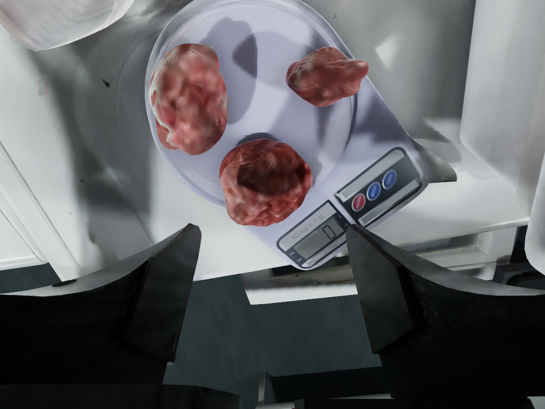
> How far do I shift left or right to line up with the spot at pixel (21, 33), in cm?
About 12 cm left, I think.
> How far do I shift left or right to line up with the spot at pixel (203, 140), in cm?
About 4 cm left, I think.
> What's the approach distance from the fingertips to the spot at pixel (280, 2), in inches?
Around 5 in to go.
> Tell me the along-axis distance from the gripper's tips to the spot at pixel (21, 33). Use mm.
56 mm ahead.
